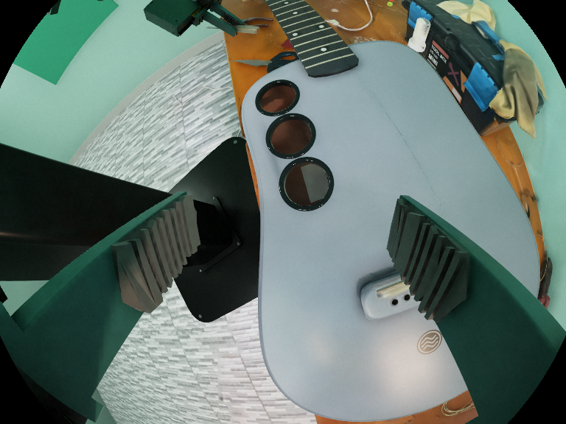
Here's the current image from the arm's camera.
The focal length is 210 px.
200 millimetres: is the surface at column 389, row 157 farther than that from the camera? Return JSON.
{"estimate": false}

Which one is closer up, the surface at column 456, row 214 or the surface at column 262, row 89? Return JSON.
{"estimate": "surface at column 456, row 214"}

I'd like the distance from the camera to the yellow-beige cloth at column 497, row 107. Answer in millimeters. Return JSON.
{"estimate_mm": 133}

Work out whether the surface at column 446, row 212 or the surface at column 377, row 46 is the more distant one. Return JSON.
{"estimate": "surface at column 377, row 46"}

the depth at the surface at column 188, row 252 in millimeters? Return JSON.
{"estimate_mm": 76}

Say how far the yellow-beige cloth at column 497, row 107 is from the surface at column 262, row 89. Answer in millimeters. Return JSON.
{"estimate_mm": 276}

